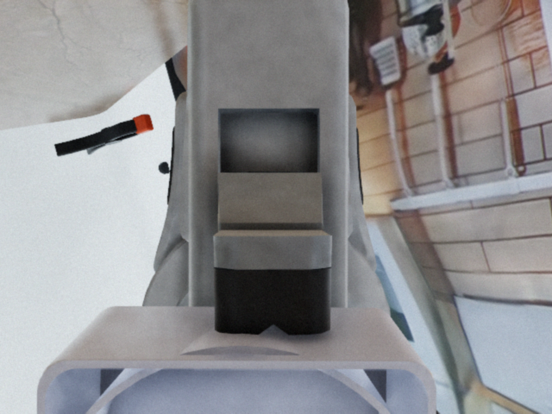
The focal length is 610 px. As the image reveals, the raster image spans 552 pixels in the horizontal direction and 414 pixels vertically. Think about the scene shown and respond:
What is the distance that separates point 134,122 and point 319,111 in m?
0.696

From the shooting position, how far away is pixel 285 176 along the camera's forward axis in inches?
4.78

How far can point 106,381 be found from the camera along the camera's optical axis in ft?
0.361

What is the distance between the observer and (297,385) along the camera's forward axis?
0.111 meters

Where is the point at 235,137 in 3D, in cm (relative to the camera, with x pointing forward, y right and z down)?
(14.1, -0.9, -1.6)

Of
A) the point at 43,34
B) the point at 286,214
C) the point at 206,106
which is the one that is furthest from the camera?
the point at 43,34

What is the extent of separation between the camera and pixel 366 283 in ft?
0.690

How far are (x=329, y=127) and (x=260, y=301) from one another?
58mm

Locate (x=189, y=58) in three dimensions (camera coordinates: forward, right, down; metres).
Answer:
(0.141, -0.020, -0.034)

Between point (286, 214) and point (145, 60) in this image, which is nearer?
point (286, 214)

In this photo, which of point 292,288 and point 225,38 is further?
point 225,38

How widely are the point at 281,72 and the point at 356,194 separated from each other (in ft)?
0.281

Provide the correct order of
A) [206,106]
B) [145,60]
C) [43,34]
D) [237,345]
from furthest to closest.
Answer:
[145,60]
[43,34]
[206,106]
[237,345]

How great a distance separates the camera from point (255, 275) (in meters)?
0.088

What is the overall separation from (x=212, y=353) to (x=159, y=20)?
446mm

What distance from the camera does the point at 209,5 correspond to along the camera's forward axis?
0.134 metres

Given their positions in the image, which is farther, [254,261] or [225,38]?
[225,38]

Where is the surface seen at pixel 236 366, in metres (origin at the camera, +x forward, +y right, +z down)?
(0.078, -0.005, 0.020)

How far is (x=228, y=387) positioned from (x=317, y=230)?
0.109 feet

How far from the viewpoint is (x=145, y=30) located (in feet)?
1.643

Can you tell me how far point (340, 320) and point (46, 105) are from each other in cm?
62.4

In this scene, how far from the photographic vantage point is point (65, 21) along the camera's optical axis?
1.433 ft

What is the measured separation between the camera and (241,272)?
8.8 centimetres
